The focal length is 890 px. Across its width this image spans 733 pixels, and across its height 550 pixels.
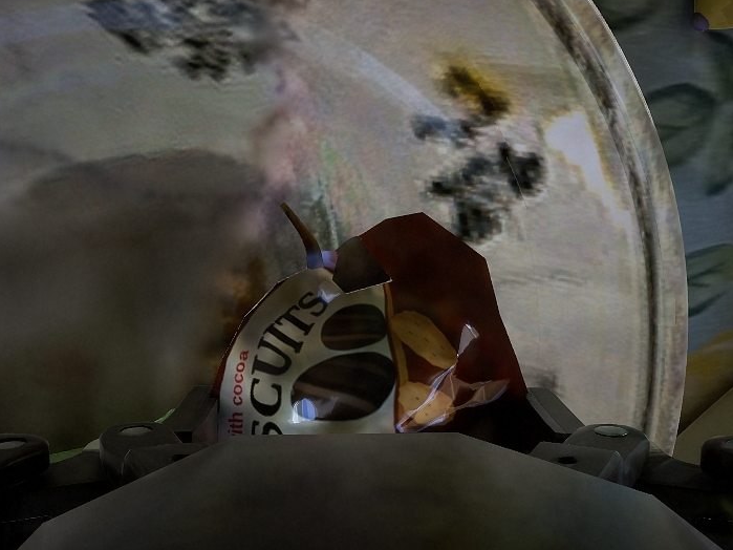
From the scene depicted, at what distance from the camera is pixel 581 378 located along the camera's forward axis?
0.300 meters

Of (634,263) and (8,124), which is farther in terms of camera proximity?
(634,263)

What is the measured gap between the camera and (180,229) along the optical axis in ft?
0.894

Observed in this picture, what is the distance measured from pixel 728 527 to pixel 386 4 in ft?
0.567

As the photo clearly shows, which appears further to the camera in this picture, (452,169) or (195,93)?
(452,169)

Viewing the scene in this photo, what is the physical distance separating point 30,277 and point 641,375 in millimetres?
192

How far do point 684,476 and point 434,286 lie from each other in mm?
56

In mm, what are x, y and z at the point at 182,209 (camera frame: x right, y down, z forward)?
(-56, -20, 271)

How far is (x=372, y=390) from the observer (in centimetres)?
16.3

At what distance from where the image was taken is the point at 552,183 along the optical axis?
0.917 feet

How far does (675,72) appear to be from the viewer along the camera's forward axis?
347mm

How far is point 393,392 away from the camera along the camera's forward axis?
0.162m

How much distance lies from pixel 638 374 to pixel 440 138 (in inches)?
3.93

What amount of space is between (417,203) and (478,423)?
0.133 meters

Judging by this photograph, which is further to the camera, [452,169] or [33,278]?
[452,169]

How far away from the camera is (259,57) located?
26.3cm

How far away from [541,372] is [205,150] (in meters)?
0.136

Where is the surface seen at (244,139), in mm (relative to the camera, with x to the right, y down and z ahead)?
(-37, -42, 273)

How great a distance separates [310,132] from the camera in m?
0.279

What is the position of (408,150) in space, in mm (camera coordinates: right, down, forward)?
(13, -40, 285)

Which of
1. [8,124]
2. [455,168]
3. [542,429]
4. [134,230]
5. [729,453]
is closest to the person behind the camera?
[729,453]

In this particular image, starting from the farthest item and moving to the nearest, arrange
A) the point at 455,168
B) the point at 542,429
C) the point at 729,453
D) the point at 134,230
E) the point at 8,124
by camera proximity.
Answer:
the point at 455,168 > the point at 134,230 > the point at 8,124 > the point at 542,429 > the point at 729,453

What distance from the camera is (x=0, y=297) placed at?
0.840ft
